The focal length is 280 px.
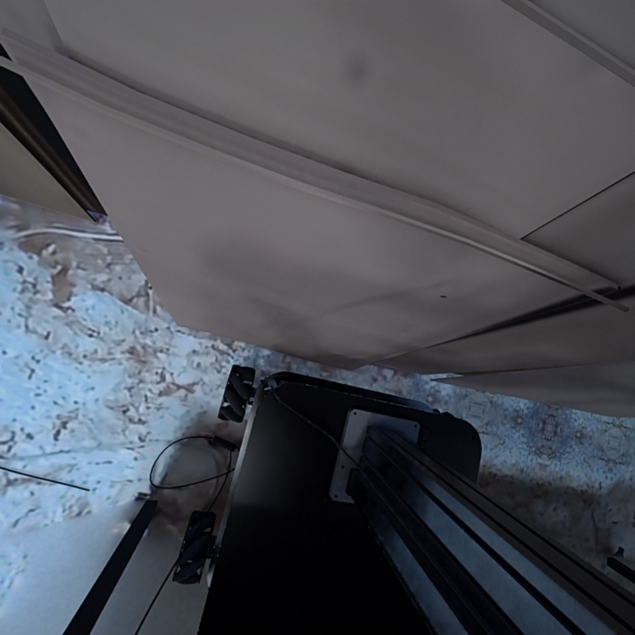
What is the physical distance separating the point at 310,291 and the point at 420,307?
0.556 feet

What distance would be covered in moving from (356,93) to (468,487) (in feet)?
1.545

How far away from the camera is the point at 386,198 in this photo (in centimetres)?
23.6

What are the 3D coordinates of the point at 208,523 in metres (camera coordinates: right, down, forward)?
(-0.283, 0.533, 0.727)

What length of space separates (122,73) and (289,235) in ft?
0.585

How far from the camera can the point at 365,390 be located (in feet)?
2.639

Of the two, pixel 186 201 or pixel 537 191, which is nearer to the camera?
pixel 537 191

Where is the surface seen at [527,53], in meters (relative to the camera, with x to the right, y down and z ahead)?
(0.111, -0.140, 0.149)

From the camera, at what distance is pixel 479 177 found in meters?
0.218

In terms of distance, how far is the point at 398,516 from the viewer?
40.6 cm

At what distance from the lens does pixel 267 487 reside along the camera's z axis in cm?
56.7

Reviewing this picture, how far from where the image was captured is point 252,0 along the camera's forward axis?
15.3 cm

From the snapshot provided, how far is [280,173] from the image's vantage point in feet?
0.757

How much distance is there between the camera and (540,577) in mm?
240

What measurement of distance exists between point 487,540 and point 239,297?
0.480 meters

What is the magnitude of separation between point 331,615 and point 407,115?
33.61 inches

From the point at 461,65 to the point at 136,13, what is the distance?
195mm

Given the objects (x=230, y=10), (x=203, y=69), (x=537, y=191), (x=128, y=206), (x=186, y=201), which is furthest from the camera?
(x=128, y=206)

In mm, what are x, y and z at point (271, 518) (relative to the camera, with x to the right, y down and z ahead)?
(-92, 405, 566)

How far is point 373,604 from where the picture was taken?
60.6 cm

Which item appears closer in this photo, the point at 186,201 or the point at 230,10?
the point at 230,10

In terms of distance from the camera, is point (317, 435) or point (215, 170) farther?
point (317, 435)

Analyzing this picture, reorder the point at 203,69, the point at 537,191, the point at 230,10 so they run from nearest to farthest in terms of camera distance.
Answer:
the point at 230,10, the point at 203,69, the point at 537,191
